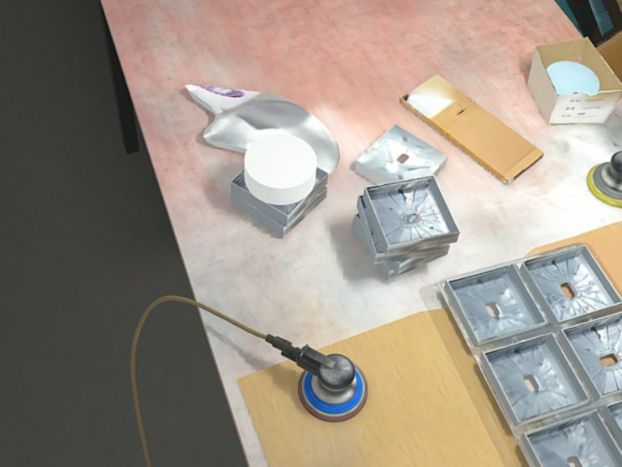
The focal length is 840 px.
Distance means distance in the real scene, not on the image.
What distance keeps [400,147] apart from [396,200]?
0.666 feet

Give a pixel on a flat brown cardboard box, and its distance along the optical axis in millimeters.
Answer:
[463, 112], 1757 millimeters

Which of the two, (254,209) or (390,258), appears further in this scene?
(254,209)

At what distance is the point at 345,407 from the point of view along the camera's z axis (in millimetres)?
1341

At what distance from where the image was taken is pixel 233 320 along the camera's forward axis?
140.1 cm

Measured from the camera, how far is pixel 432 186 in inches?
59.71

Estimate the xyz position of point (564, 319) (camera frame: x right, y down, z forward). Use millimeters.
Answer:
(443, 149, 1470)

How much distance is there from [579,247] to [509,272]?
0.461 feet

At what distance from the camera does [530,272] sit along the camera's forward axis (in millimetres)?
1526

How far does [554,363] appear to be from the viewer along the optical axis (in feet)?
4.647

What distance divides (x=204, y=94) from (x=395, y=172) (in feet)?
1.403

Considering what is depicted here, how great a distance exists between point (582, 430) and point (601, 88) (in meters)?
0.773

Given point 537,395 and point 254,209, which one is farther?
point 254,209

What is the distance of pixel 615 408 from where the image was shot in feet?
4.488

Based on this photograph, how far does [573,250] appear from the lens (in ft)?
5.043

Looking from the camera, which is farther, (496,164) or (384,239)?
(496,164)

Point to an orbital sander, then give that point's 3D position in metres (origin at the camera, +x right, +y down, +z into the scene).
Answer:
(330, 400), at (0.032, 0.265, 1.336)

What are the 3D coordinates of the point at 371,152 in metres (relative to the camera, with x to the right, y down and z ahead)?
(0.119, -0.159, 1.655)

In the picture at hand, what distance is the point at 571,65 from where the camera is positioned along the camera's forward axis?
5.891 ft
